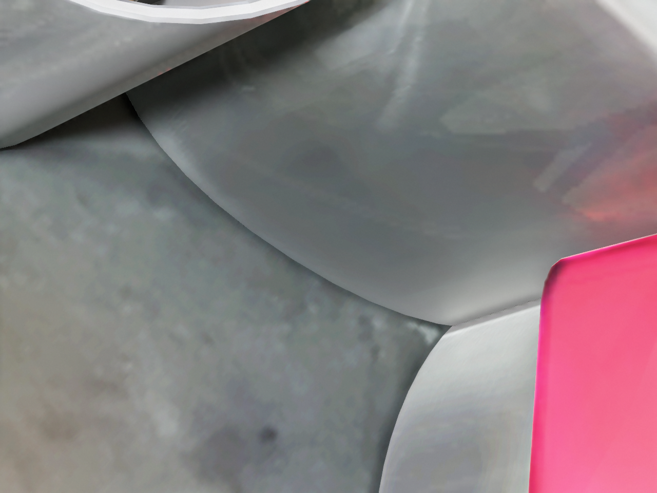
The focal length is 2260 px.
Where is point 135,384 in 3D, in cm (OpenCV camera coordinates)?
(-3.8, 2.7, 44.9)

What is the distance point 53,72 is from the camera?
1.206 ft

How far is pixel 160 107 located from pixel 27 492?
0.262 feet

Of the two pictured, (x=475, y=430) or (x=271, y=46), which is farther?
(x=475, y=430)

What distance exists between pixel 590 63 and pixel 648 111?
13mm

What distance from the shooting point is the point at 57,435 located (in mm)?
439

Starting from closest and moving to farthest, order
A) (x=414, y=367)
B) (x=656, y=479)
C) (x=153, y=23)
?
(x=153, y=23) < (x=656, y=479) < (x=414, y=367)

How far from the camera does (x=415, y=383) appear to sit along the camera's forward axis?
0.47 meters

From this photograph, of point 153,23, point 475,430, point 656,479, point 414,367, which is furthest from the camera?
point 414,367

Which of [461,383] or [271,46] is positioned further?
[461,383]

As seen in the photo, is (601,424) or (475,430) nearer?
(601,424)

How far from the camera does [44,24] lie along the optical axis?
34.4 cm

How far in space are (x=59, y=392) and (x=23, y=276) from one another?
0.078ft

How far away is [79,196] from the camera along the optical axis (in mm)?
451

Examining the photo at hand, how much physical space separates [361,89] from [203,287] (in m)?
0.08

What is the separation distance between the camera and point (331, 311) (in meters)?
0.47

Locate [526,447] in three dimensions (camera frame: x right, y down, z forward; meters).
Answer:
(0.036, 0.037, 0.415)

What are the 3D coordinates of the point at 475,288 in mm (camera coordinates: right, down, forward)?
(29, 8, 448)

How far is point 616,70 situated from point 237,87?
0.10m

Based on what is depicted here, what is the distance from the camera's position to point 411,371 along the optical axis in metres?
0.48

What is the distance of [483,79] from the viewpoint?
0.37 metres

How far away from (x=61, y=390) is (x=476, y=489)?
0.08m

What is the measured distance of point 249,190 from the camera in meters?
0.45
